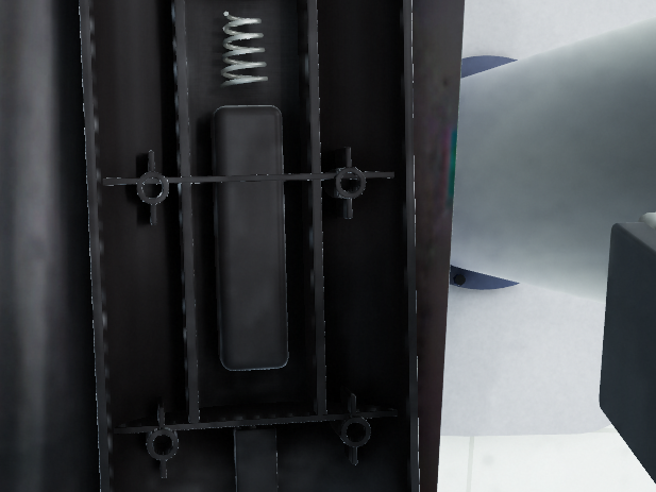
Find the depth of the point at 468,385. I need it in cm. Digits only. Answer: 94.1
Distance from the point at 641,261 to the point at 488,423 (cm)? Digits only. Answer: 87.9
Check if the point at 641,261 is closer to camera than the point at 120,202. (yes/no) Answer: Yes.
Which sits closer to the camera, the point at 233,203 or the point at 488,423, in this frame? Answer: point at 233,203
